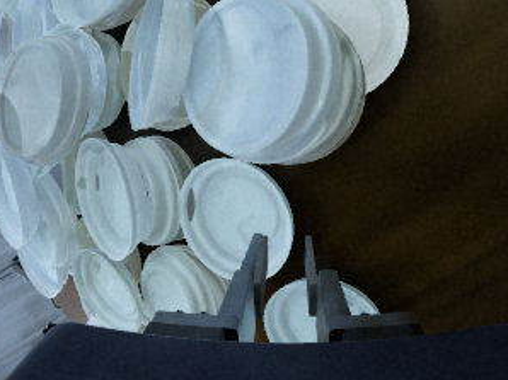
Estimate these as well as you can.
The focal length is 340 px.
Question: Q: in the gripper frame, how should the end effector translate to align with pixel 29,212?
A) left: 187 mm; up: 11 mm
B) right: 187 mm; up: 11 mm
Answer: A

Question: Does reaching pixel 77,195 mean moving the hand left or right?
A) left
B) right
Answer: A

Question: Is the gripper going to be short of pixel 300,201 even after moving 60 mm in the direction it points?
A) Yes
B) No
Answer: B

Question: If I'm looking through this camera, how far away is pixel 29,212?
A) 193 mm
B) 119 mm
Answer: A

